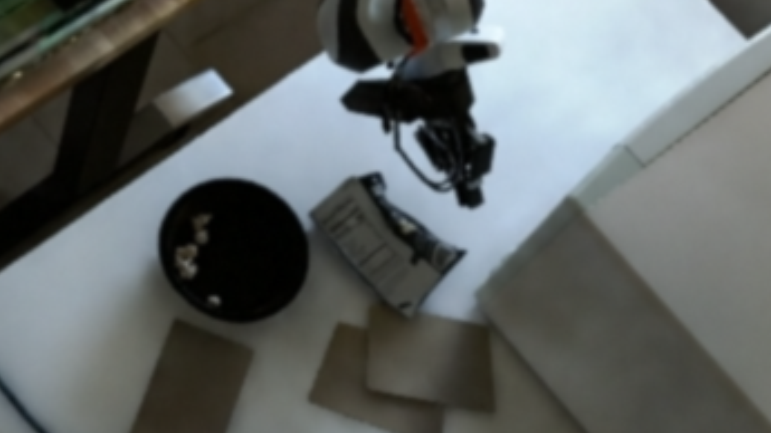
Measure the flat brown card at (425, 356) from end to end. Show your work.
Physical size ≈ 15.7 cm
Edges: (366, 345), (491, 370)
Apparent size = √((491 − 366)² + (370 − 345)²) = 127 px
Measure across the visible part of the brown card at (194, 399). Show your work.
Physical size ≈ 10.1 cm
Edges: (150, 382), (232, 414)
Apparent size = √((232 − 150)² + (414 − 382)²) = 88 px
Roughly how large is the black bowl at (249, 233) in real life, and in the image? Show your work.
Physical size ≈ 17.8 cm
Edges: (159, 251), (307, 251)
Apparent size = 307 − 159 = 148 px
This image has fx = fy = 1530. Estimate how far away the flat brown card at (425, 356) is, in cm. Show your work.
Distance from the camera = focal length × physical size / apparent size = 1530 × 15.7 / 127 = 189.1 cm
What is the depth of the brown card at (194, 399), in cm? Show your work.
Distance from the camera = focal length × physical size / apparent size = 1530 × 10.1 / 88 = 175.6 cm
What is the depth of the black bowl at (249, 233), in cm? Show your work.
Distance from the camera = focal length × physical size / apparent size = 1530 × 17.8 / 148 = 184.0 cm
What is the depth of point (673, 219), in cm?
162.2
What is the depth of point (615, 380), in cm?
170.9
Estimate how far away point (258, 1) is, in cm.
290.5
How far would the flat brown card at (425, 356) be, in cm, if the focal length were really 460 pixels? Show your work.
Distance from the camera = focal length × physical size / apparent size = 460 × 15.7 / 127 = 56.9 cm
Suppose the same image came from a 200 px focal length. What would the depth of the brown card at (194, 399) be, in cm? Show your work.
Distance from the camera = focal length × physical size / apparent size = 200 × 10.1 / 88 = 23.0 cm
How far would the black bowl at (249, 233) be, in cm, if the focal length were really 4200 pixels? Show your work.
Distance from the camera = focal length × physical size / apparent size = 4200 × 17.8 / 148 = 505.1 cm
